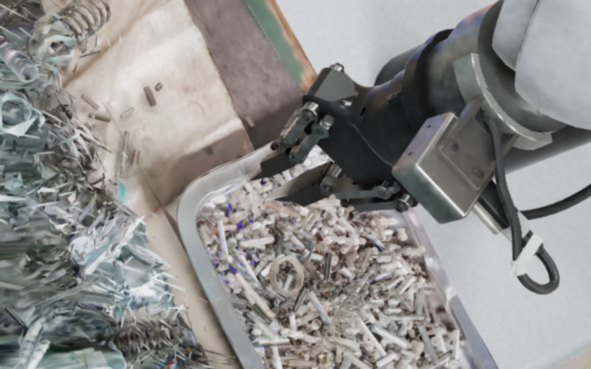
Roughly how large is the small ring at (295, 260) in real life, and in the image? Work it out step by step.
Real span ≈ 2.5 cm
Opposite edges: (286, 256), (286, 296)
Span in the image = 296 - 256 = 40 px
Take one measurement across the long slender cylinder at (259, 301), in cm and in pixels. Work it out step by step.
Real span ≈ 3.6 cm
Opposite edges: (235, 274), (273, 317)
Span in the image = √((273 - 235)² + (317 - 274)²) = 57 px
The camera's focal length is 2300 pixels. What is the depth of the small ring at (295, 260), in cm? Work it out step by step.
Distance from the camera = focal length · real span / span in the image = 2300 · 2.5 / 40 = 143.8 cm
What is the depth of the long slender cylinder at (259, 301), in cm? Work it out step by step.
Distance from the camera = focal length · real span / span in the image = 2300 · 3.6 / 57 = 145.3 cm
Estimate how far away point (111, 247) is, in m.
1.342
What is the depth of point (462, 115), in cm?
117.4
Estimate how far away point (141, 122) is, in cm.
142.2
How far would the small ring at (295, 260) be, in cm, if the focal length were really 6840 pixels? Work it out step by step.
Distance from the camera = focal length · real span / span in the image = 6840 · 2.5 / 40 = 427.5 cm
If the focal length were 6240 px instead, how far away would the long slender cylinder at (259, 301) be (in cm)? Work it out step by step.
Distance from the camera = focal length · real span / span in the image = 6240 · 3.6 / 57 = 394.1 cm
